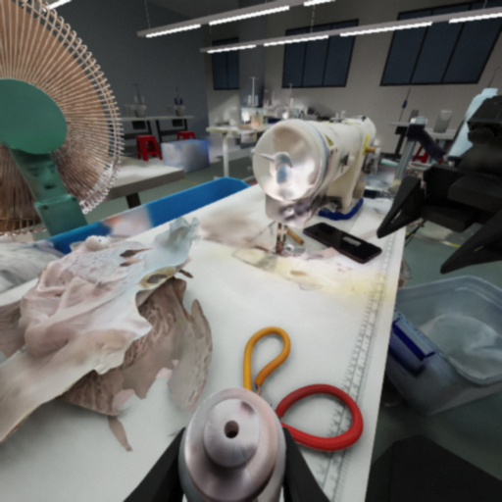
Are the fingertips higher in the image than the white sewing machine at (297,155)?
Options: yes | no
no
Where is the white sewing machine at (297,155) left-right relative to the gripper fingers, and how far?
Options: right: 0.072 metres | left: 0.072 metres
right: 0.072 metres
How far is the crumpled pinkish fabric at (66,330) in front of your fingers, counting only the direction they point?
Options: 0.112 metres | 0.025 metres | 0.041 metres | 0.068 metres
0.112 metres
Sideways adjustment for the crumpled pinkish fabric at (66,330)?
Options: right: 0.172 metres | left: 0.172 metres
left: 0.172 metres
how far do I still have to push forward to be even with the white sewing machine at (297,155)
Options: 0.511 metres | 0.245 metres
0.245 metres
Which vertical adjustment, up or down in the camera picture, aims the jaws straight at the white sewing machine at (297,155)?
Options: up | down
up
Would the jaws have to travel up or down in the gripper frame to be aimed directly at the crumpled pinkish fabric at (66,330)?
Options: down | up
down
